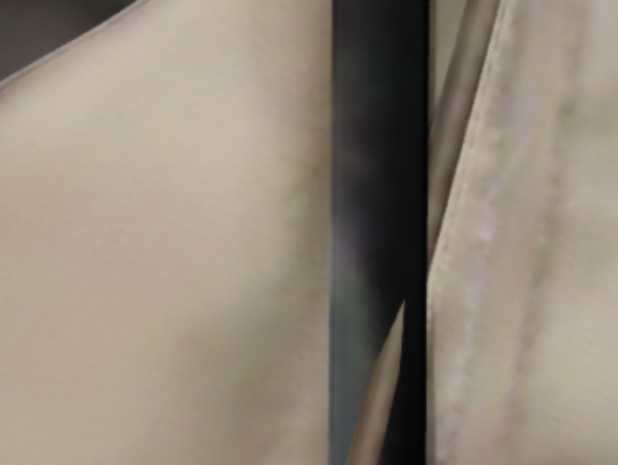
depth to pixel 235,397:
15.8 centimeters
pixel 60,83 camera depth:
15.8 centimeters
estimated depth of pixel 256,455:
15.8 centimeters
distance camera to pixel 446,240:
16.4 centimeters
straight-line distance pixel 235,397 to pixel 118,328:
2.2 centimeters
